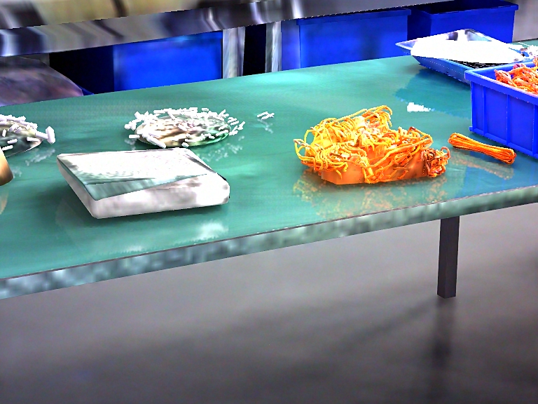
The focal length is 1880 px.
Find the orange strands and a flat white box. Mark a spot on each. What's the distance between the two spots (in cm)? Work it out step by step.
Orange strands: pixel (370, 136), depth ~ 408.3 cm
Flat white box: pixel (181, 175), depth ~ 381.2 cm
Gap across the image ~ 40.9 cm
Depth gap = 408.3 - 381.2 = 27.1 cm
Straight-line distance = sqrt(gap across the image**2 + depth gap**2) = sqrt(40.9**2 + 27.1**2) = 49.1 cm
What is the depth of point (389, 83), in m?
4.894
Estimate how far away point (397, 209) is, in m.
3.883
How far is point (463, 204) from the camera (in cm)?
396.7
